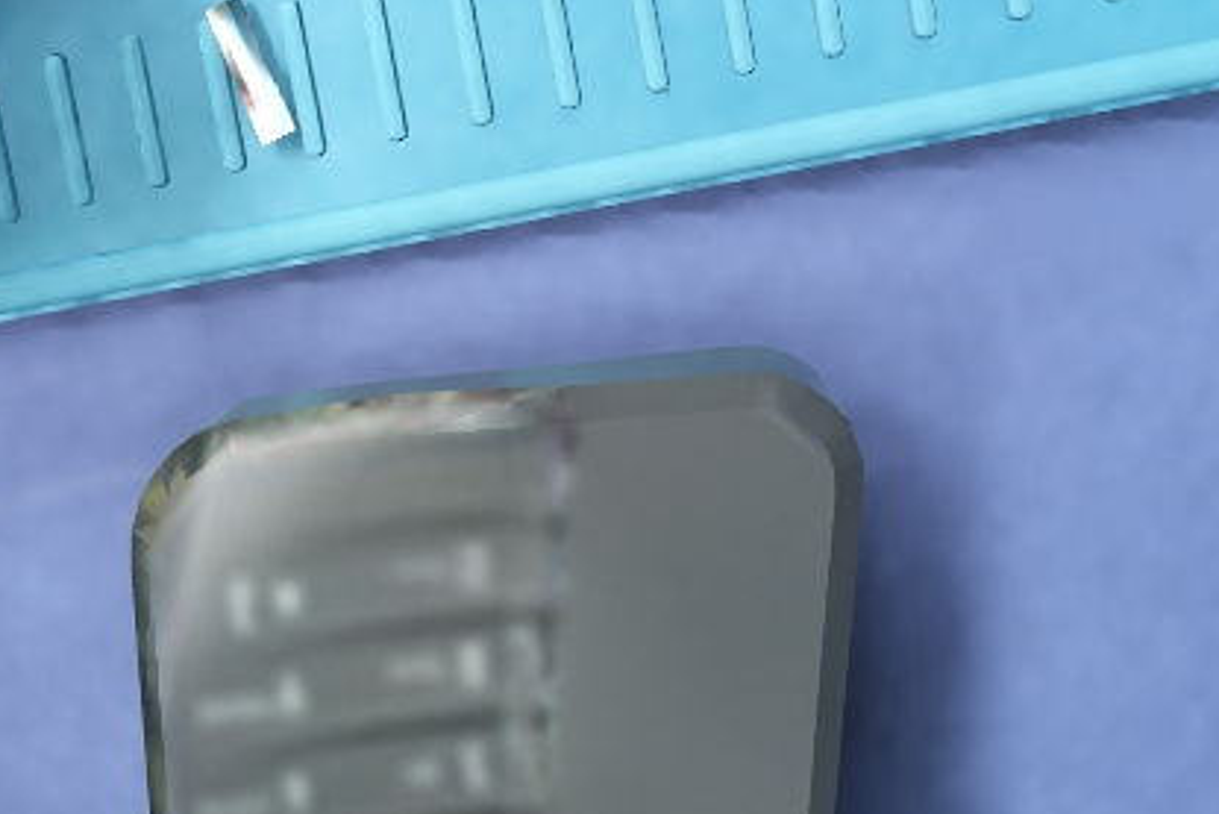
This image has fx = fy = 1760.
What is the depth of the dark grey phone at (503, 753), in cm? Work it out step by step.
Real size ~ 4.8 cm
Opposite edges: (144, 753), (839, 753)
Size in the image = 839 - 144 = 695 px
Distance = focal length * real size / size in the image = 1760 * 4.8 / 695 = 12.2 cm
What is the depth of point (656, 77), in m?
0.140
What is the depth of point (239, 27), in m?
0.140
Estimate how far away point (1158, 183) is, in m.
0.144
